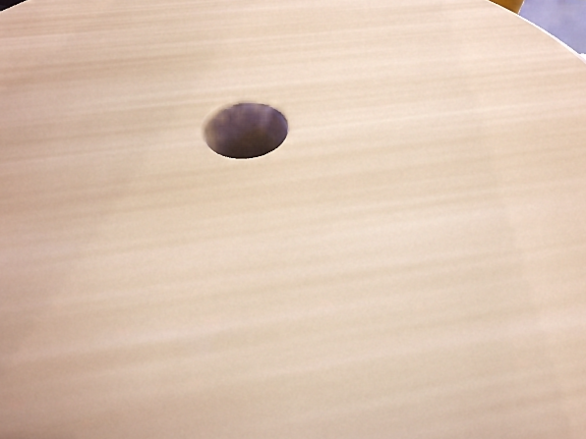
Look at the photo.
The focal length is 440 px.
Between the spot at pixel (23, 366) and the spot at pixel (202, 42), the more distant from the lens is the spot at pixel (202, 42).
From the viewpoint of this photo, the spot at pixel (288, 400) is 3.4 centimeters away.
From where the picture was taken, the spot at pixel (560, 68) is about 5.9 centimeters away.
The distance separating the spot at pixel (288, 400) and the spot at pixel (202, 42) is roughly 5.2 centimeters.
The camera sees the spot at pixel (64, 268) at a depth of 4.2 centimeters.
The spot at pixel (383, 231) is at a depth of 4.3 centimeters.
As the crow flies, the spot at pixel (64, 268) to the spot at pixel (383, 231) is 3.0 centimeters.
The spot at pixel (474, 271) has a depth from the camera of 4.0 centimeters.
